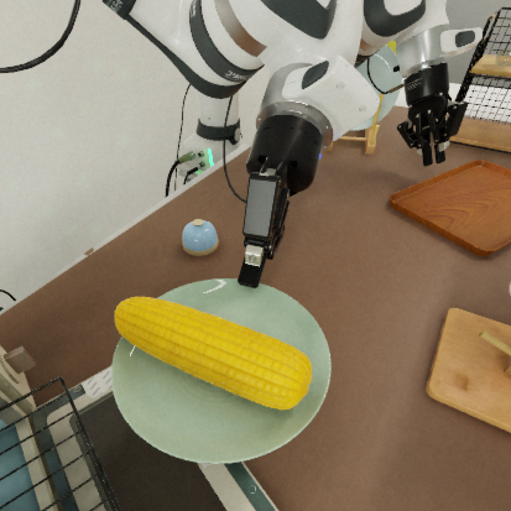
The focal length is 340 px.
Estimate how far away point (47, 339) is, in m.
0.483
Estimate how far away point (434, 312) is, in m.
0.489
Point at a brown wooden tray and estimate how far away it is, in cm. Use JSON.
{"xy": [488, 214], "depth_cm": 63.9}
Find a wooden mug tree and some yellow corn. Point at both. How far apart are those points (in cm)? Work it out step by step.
Wooden mug tree: pixel (510, 382), depth ≈ 39.7 cm
Yellow corn: pixel (234, 353), depth ≈ 24.8 cm
Offset across the image ≈ 33.0 cm
Depth offset = 39.7 - 24.8 = 14.9 cm
Distance = √(offset across the image² + depth offset²) = √(33.0² + 14.9²) = 36.2 cm
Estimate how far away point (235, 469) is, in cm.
31.7
